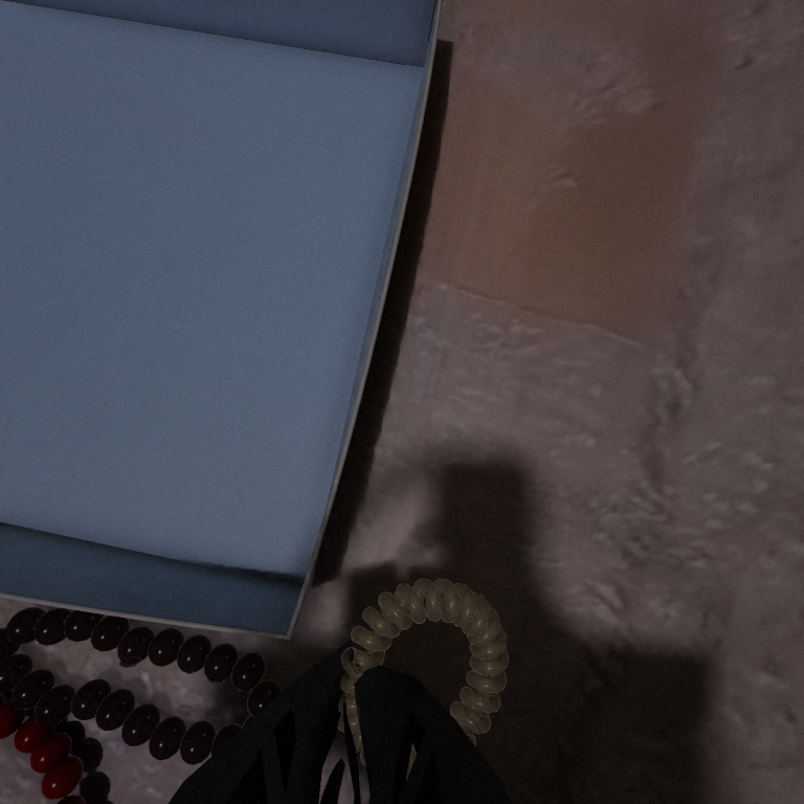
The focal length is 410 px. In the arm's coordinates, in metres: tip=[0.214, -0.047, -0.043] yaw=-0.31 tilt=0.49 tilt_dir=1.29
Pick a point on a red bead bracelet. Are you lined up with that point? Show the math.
Red bead bracelet: pixel (59, 780)
Going straight down, the gripper lands at: (374, 613)
Gap right in the picture ≈ -0.089 m
Gap up in the picture ≈ -0.042 m
Picture right, in the arm's axes = (cos(yaw), sin(yaw)) = (cos(-0.31), sin(-0.31)) = (0.952, -0.305)
Picture up, in the arm's axes = (-sin(yaw), cos(yaw)) = (0.305, 0.952)
Move = gap right * picture right + gap up * picture up = -0.089 * (0.952, -0.305) + (-0.042) * (0.305, 0.952) = (-0.098, -0.013) m
New position = tip + move = (0.214, -0.047) + (-0.098, -0.013) = (0.116, -0.060) m
Distance to move = sqrt((-0.098)^2 + (-0.013)^2) = 0.099 m
Lined up (within 0.02 m)? 0.099 >= 0.02, so no
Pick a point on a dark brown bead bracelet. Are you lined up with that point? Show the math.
Dark brown bead bracelet: pixel (24, 685)
Going straight down, the gripper lands at: (374, 613)
Gap right in the picture ≈ -0.106 m
Gap up in the picture ≈ -0.018 m
Picture right, in the arm's axes = (cos(yaw), sin(yaw)) = (cos(-0.31), sin(-0.31)) = (0.952, -0.305)
Picture up, in the arm's axes = (-sin(yaw), cos(yaw)) = (0.305, 0.952)
Move = gap right * picture right + gap up * picture up = -0.106 * (0.952, -0.305) + (-0.018) * (0.305, 0.952) = (-0.106, 0.015) m
New position = tip + move = (0.214, -0.047) + (-0.106, 0.015) = (0.108, -0.032) m
Distance to move = sqrt((-0.106)^2 + 0.015^2) = 0.107 m
Lined up (within 0.02 m)? 0.107 >= 0.02, so no
